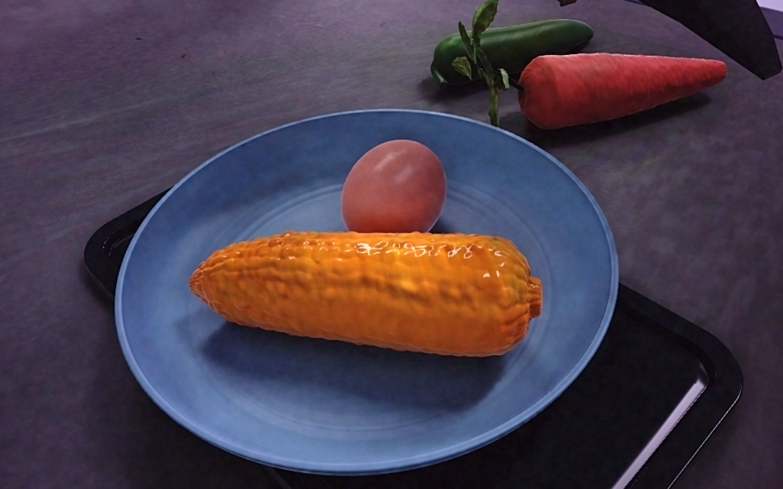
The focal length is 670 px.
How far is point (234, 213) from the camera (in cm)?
32.6
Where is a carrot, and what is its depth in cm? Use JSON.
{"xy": [577, 89], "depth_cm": 36.1}
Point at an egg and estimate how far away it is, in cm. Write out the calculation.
Position in the image: (384, 199)
Edges: (343, 186), (446, 186)
Size in the image = 446 − 343 = 103 px
Actual size ≈ 4.5 cm
Distance from the camera = focal length × actual size / size in the image = 670 × 4.5 / 103 = 29.3 cm
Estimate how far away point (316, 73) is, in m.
0.451
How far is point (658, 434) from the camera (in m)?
0.241
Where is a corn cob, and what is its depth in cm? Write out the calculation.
Position in the image: (363, 287)
Edges: (188, 279), (542, 299)
Size in the image = √((542 − 188)² + (299 − 279)²) = 355 px
Actual size ≈ 13.3 cm
Distance from the camera = focal length × actual size / size in the image = 670 × 13.3 / 355 = 25.1 cm
